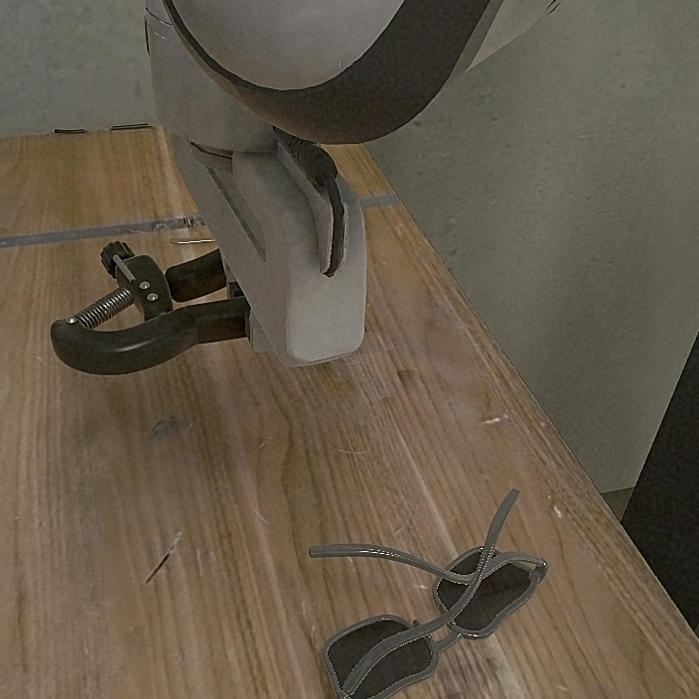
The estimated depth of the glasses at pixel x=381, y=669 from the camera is 0.41 m.
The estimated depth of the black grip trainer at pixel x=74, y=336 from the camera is 0.39 m.
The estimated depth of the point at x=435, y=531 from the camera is 0.48 m.
